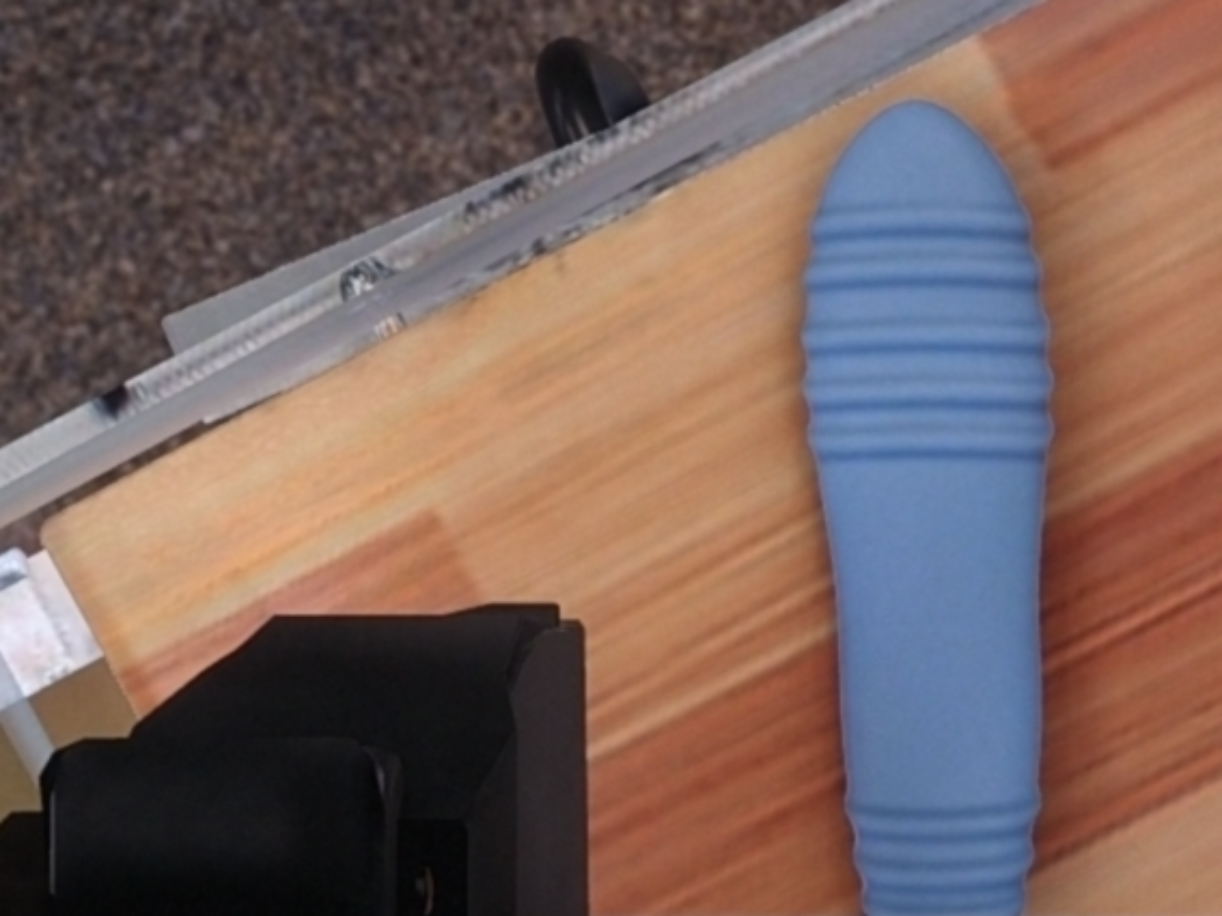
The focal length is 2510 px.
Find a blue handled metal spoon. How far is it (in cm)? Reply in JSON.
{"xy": [912, 643], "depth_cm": 23.6}
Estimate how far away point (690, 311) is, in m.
0.24
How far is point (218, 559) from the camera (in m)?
0.24
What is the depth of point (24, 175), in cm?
76.8
